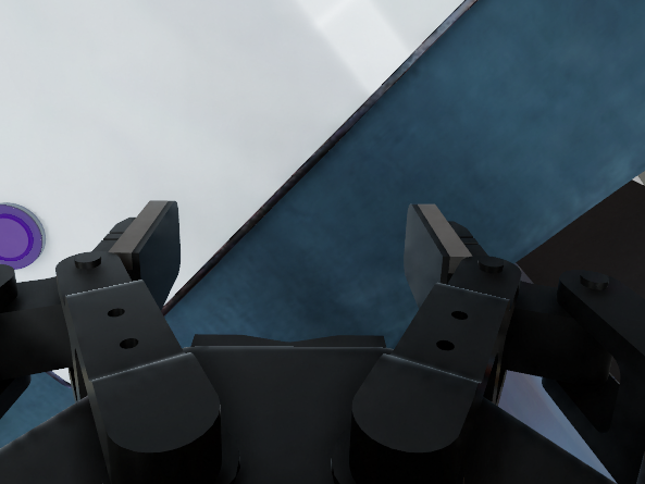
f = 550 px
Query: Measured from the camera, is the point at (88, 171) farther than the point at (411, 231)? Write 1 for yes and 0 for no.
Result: 1
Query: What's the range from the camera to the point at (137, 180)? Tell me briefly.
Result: Looks like 23.8cm.
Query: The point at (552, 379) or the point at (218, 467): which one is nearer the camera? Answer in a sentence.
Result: That's the point at (218, 467).
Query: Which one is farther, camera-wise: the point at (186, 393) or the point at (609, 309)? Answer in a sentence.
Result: The point at (609, 309) is the farther one.
